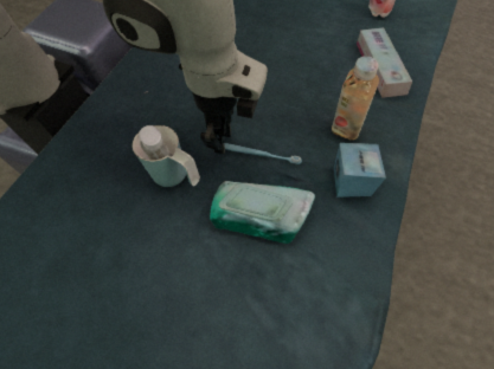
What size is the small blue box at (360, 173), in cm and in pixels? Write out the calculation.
Physical size ≈ 10.5 cm
Edges: (360, 143), (360, 196)
Size in the image = 196 - 143 = 53 px
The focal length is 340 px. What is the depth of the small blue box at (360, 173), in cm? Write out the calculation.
Depth = focal length * physical size / size in the image = 340 * 10.5 / 53 = 67.4 cm
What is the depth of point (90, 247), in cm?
61.6
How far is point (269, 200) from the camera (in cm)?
60.7
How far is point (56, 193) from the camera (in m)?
0.661
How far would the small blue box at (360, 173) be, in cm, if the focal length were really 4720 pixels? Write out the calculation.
Depth = focal length * physical size / size in the image = 4720 * 10.5 / 53 = 935.1 cm
